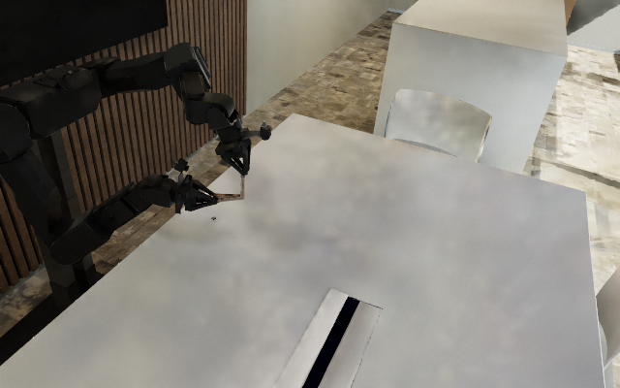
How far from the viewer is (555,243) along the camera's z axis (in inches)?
58.59

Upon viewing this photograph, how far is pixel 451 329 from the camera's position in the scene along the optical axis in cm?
117.4

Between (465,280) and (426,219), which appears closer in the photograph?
(465,280)

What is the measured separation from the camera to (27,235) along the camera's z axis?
7.966ft

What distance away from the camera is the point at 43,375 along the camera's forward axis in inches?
38.73

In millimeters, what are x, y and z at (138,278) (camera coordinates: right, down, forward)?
(-440, 217, 1225)

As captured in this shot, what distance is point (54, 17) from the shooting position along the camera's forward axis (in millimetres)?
2163

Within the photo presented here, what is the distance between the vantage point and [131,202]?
129.9 centimetres

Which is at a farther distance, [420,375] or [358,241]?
[358,241]

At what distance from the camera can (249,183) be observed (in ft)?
5.316

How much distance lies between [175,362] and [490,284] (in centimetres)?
84.2

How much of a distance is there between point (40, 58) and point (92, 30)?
331mm

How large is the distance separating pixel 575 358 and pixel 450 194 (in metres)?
0.676

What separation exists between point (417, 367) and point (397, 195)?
2.237ft

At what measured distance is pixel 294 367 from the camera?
1.047 meters

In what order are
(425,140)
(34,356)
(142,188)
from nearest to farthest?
(34,356), (142,188), (425,140)

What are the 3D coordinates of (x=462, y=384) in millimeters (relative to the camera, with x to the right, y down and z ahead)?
(334, 417, 1049)
